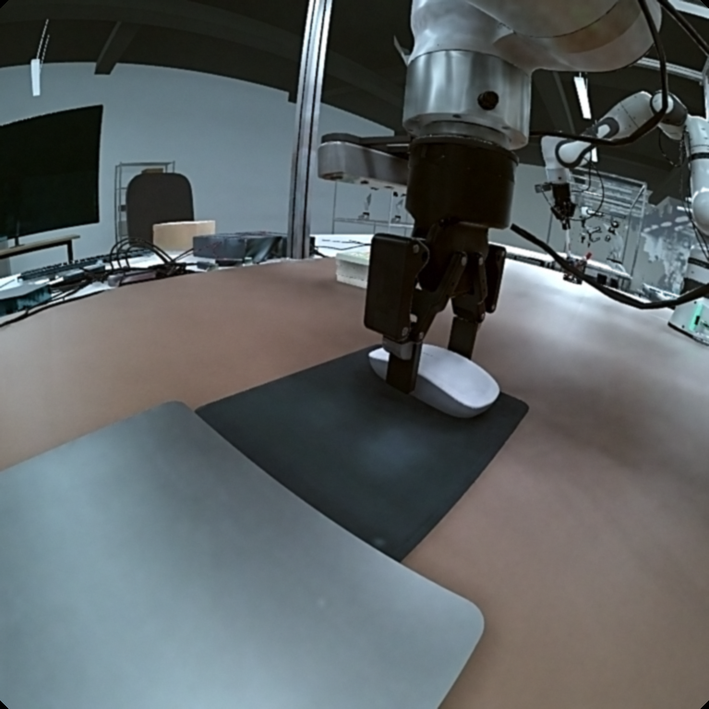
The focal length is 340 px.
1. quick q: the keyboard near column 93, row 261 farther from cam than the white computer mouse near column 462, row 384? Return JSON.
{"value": true}
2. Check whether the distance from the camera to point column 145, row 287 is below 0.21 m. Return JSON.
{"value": false}
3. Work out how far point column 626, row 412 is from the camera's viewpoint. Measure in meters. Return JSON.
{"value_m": 0.251}
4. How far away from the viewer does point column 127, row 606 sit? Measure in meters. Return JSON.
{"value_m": 0.077}
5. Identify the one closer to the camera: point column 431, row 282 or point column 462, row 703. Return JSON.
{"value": "point column 462, row 703"}
